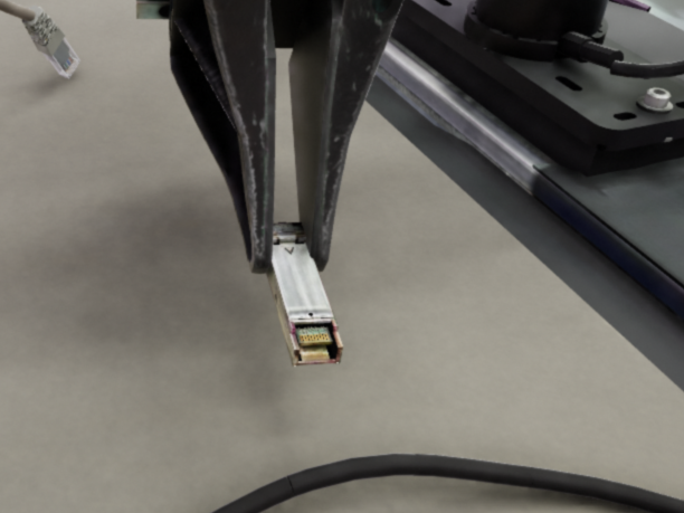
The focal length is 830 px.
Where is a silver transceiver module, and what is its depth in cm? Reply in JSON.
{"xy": [297, 290], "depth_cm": 24.1}
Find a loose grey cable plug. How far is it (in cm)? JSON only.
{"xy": [55, 40], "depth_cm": 41.0}
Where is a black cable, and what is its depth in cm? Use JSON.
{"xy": [273, 494], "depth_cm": 21.8}
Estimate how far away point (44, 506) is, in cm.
23.0
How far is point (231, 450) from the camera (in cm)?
24.8
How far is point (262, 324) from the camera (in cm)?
29.2
